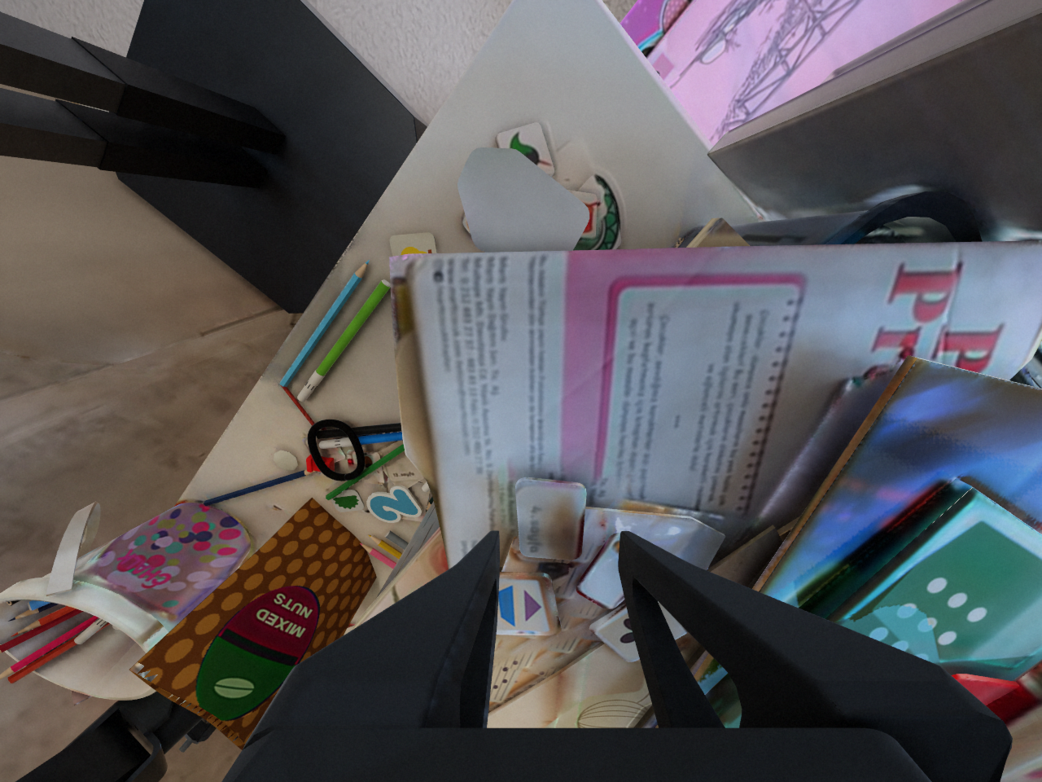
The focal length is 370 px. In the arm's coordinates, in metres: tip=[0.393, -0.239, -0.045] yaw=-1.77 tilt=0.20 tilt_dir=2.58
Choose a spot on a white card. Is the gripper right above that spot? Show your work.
White card: at (564, 509)
Going straight down, the gripper lands at: (558, 518)
Gap right in the picture ≈ 0.002 m
Gap up in the picture ≈ 0.005 m
Picture right, in the arm's axes = (cos(yaw), sin(yaw)) = (cos(-1.77), sin(-1.77)) = (-0.198, -0.980)
Picture up, in the arm's axes = (-sin(yaw), cos(yaw)) = (0.980, -0.198)
Move = gap right × picture right + gap up × picture up = 0.002 × (-0.198, -0.980) + 0.005 × (0.980, -0.198) = (0.005, -0.003) m
New position = tip + move = (0.393, -0.239) + (0.005, -0.003) = (0.398, -0.242) m
Length of the move = √(0.005² + (-0.003)²) = 0.006 m
Lined up (within 0.02 m)? 0.006 < 0.02, so yes
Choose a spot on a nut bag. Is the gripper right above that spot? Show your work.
Nut bag: at (277, 609)
Going straight down, the gripper lands at: (558, 518)
Gap right in the picture ≈ -0.261 m
Gap up in the picture ≈ -0.248 m
Picture right, in the arm's axes = (cos(yaw), sin(yaw)) = (cos(-1.77), sin(-1.77)) = (-0.198, -0.980)
Picture up, in the arm's axes = (-sin(yaw), cos(yaw)) = (0.980, -0.198)
Move = gap right × picture right + gap up × picture up = -0.261 × (-0.198, -0.980) + (-0.248) × (0.980, -0.198) = (-0.191, 0.305) m
New position = tip + move = (0.393, -0.239) + (-0.191, 0.305) = (0.202, 0.066) m
Length of the move = √((-0.191)² + 0.305²) = 0.360 m
Lined up (within 0.02 m)? 0.360 ≥ 0.02, so no
